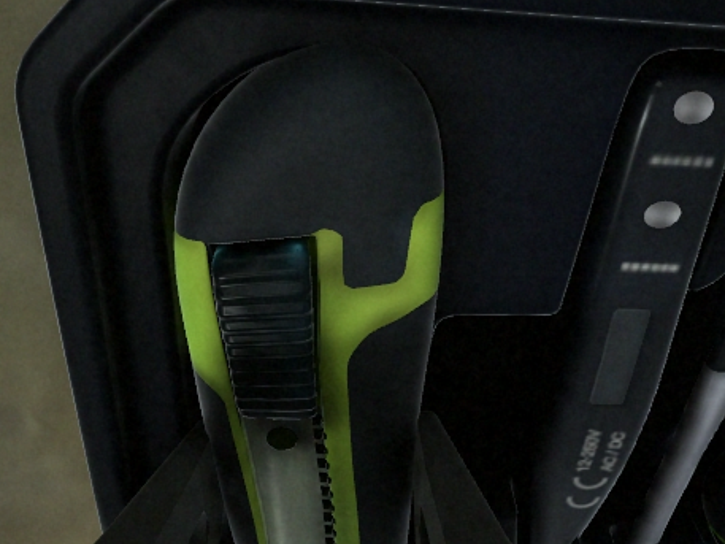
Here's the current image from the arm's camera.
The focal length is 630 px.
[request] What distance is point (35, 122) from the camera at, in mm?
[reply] 74 mm
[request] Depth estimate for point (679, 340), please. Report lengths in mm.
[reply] 121 mm
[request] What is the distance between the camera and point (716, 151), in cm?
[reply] 8.0 cm
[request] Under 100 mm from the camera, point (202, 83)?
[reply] yes
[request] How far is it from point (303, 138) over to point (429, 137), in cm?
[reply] 1.5 cm
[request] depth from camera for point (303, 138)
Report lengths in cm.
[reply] 7.2 cm
